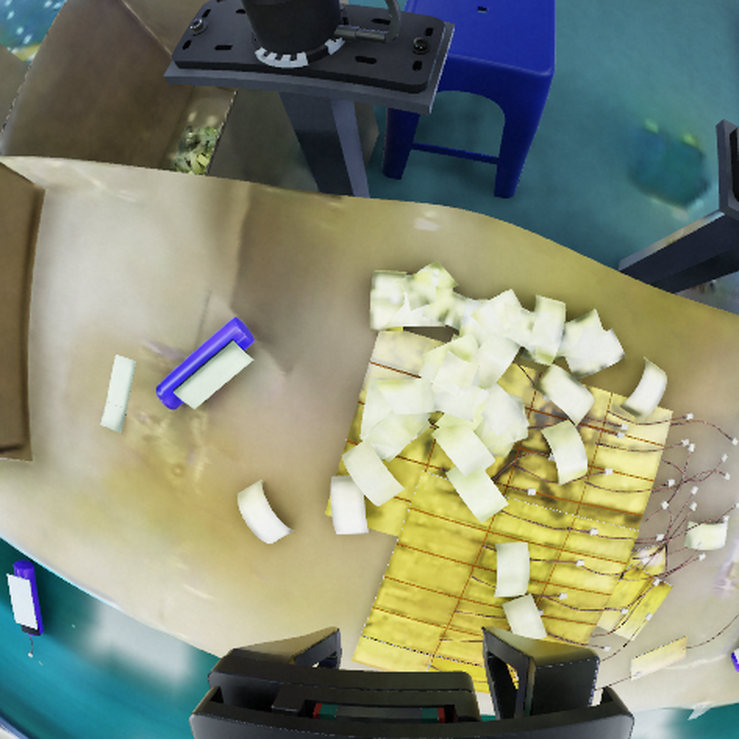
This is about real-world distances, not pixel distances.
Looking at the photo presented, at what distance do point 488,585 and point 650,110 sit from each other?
1.410 meters

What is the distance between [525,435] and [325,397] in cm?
11.6

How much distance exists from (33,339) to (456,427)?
312 millimetres

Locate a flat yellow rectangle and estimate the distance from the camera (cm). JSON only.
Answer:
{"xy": [660, 658], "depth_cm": 23.4}

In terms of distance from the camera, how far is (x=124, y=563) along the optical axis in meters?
0.267

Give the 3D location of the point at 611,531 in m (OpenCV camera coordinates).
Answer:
(0.146, 0.103, 0.236)

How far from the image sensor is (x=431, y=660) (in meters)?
0.250

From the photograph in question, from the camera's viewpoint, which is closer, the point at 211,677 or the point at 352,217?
the point at 211,677

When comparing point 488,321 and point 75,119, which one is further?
point 75,119

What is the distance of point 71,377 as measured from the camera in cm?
27.4

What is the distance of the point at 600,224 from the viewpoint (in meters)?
1.006

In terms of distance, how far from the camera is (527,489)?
24.5 centimetres

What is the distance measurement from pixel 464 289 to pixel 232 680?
0.225m

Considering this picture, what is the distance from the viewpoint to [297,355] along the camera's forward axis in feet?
0.858

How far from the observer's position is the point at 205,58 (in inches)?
10.15

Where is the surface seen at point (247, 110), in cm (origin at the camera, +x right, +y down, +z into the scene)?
(-17.6, -35.1, 53.2)

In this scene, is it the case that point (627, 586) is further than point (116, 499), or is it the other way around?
point (116, 499)

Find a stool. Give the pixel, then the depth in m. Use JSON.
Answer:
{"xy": [514, 38], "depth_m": 0.588}

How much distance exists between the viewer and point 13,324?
0.860 ft
